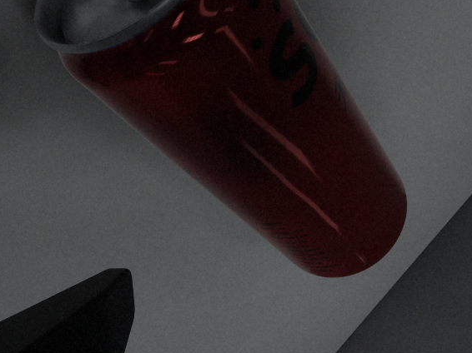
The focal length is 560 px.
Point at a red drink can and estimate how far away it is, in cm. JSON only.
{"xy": [183, 7], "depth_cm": 11.5}
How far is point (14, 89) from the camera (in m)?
0.173
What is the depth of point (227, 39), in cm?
12.2
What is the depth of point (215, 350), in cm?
33.3
